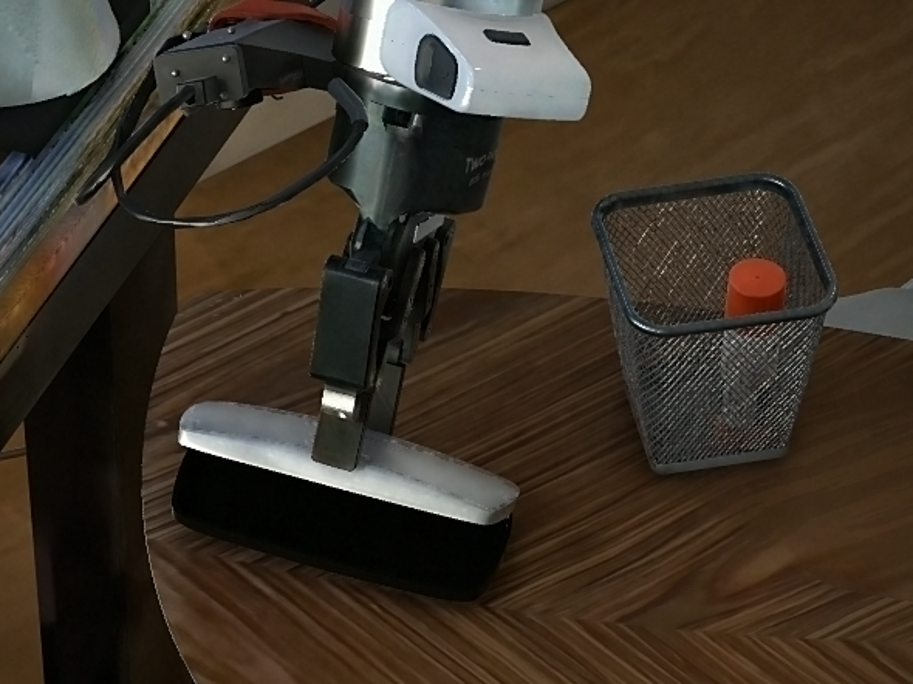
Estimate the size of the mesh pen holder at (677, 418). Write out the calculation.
True size ~ 13.6 cm
Edges: (699, 179), (756, 460)
Apparent size = sqrt((756 - 699)**2 + (460 - 179)**2) = 287 px
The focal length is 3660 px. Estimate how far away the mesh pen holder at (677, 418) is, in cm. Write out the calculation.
Depth = focal length * true size / apparent size = 3660 * 13.6 / 287 = 173.4 cm
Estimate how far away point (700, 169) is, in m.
3.552
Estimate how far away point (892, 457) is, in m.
1.753
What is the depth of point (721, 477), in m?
1.745
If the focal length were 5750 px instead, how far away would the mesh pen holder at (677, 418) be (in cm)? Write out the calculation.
Depth = focal length * true size / apparent size = 5750 * 13.6 / 287 = 272.5 cm
